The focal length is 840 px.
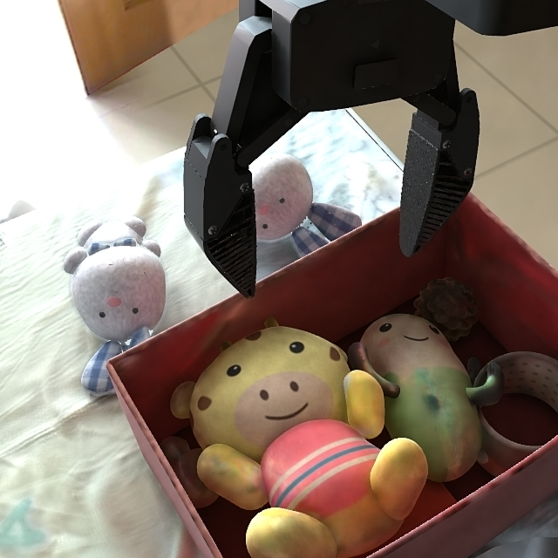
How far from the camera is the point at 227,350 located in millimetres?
575

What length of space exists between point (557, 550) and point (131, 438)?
0.461 metres

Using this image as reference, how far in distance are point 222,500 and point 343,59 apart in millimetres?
364

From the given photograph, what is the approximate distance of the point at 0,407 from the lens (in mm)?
666

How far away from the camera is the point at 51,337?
704 millimetres

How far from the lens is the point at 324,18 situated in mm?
334

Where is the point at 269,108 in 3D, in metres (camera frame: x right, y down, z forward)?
(-0.004, -0.075, 0.372)

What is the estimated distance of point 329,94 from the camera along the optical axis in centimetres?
35.5

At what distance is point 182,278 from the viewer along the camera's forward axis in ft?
2.410

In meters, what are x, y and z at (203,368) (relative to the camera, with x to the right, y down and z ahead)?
(-0.054, 0.064, 0.598)

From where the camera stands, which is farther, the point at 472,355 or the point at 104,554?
the point at 472,355

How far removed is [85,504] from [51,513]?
0.025m

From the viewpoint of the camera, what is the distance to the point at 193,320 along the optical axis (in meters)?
0.553

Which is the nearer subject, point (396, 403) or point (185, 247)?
point (396, 403)

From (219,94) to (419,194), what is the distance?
12.7 centimetres

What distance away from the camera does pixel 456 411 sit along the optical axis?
555mm

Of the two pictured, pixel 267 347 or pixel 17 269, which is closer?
pixel 267 347
